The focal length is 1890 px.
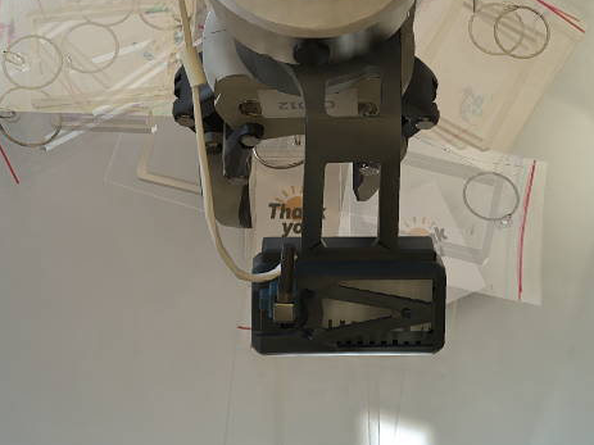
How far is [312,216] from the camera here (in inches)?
25.55

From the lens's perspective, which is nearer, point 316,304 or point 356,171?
point 316,304

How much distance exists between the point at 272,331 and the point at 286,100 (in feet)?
0.309

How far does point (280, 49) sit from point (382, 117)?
0.042 meters

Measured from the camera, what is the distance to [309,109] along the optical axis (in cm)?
64.0

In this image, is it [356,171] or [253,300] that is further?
[356,171]

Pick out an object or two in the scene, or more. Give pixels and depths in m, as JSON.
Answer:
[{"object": "bagged keychain", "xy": [93, 123], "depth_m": 0.785}]

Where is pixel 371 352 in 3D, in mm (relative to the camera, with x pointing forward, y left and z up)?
(658, -26, -45)

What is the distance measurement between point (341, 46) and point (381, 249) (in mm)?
73

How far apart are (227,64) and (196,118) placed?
0.092 m

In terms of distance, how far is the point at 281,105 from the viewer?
705mm

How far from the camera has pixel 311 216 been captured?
64.9cm

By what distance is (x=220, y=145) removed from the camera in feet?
2.448

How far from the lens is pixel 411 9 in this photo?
0.670 meters

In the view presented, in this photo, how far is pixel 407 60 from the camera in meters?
0.693

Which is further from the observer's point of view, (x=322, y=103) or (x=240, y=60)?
(x=240, y=60)

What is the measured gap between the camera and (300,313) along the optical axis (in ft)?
2.153

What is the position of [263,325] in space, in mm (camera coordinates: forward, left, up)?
(657, 12, -36)
